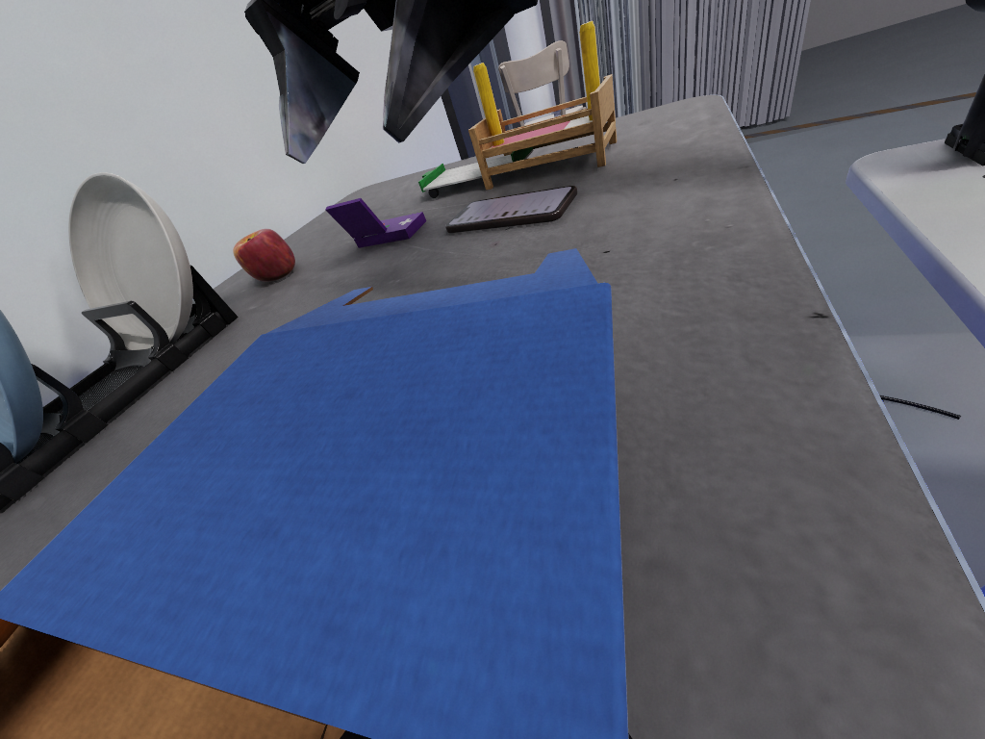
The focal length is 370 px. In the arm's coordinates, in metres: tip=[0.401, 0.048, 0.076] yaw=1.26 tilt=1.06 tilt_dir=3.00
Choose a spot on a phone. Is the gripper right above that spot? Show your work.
Phone: at (546, 212)
Going straight down, the gripper lands at: (518, 703)
Gap right in the picture ≈ 0.056 m
Gap up in the picture ≈ 0.399 m
Picture right, in the arm's axes = (cos(yaw), sin(yaw)) = (cos(1.26), sin(1.26)) = (0.306, 0.952)
Picture up, in the arm's axes = (-sin(yaw), cos(yaw)) = (-0.952, 0.306)
Move = gap right × picture right + gap up × picture up = 0.056 × (0.306, 0.952) + 0.399 × (-0.952, 0.306) = (-0.363, 0.175) m
Goal = tip + move = (0.401, 0.048) + (-0.363, 0.175) = (0.038, 0.223) m
Distance to move = √((-0.363)² + 0.175²) = 0.403 m
Lined up (within 0.02 m)? 0.403 ≥ 0.02, so no
